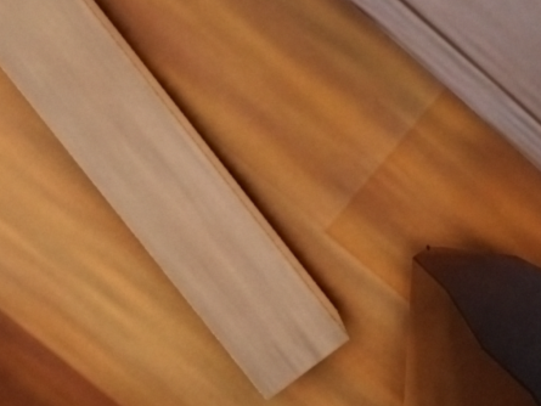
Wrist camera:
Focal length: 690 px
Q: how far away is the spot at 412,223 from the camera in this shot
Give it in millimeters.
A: 77 mm
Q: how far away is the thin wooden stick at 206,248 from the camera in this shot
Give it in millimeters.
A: 65 mm
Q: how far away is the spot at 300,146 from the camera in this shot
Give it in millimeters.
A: 75 mm
